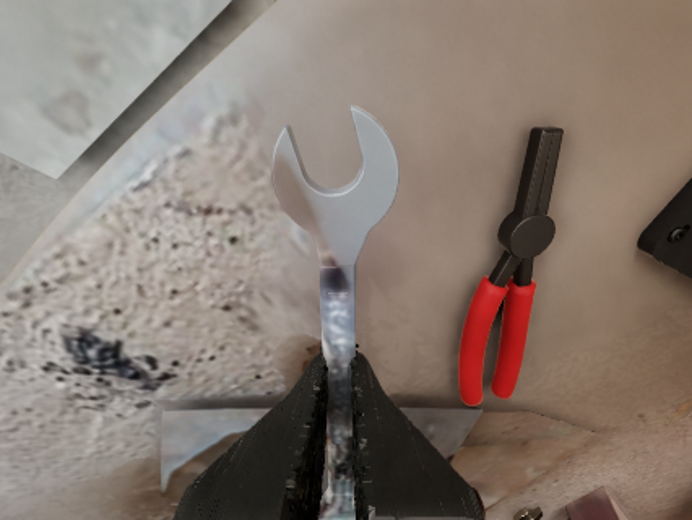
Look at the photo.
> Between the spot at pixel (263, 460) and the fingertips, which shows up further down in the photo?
The spot at pixel (263, 460)
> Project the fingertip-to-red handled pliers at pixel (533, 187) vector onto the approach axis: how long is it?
Approximately 49 millimeters
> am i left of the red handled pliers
Yes
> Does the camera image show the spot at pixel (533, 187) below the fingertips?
No
